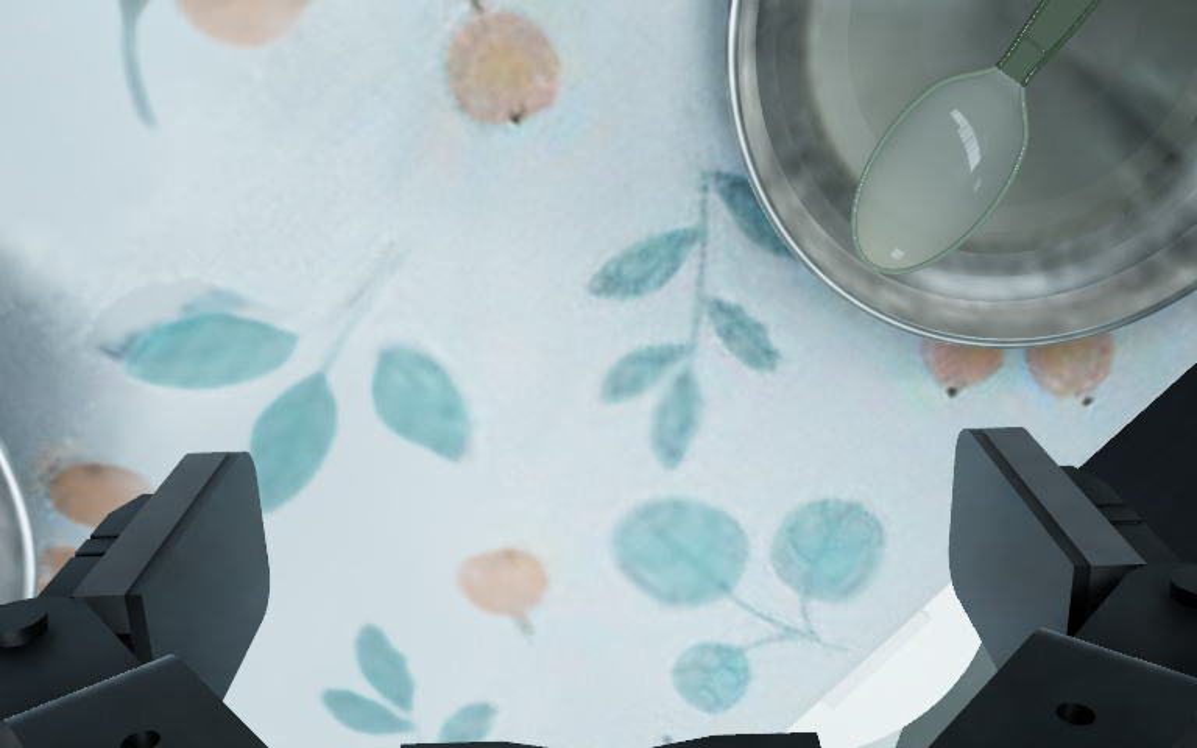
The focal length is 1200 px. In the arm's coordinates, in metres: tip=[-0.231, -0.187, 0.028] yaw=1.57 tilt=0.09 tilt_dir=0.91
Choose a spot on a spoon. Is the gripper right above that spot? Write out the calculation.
Spoon: at (917, 172)
Spot straight below the gripper: (561, 227)
Error right in the image ≈ 0.079 m
Error up in the image ≈ 0.009 m
Image right, in the arm's axes = (cos(yaw), sin(yaw)) = (cos(1.57), sin(1.57)) = (0.001, 1.000)
Image up, in the arm's axes = (-sin(yaw), cos(yaw)) = (-1.000, 0.001)
Move = error right · image right + error up · image up = 0.079 · (0.001, 1.000) + 0.009 · (-1.000, 0.001) = (-0.009, 0.079) m
Target = tip + move = (-0.231, -0.187) + (-0.009, 0.079) = (-0.240, -0.108) m
Length of the move = √((-0.009)² + 0.079²) = 0.080 m
Lined up (within 0.02 m)? 0.080 ≥ 0.02, so no
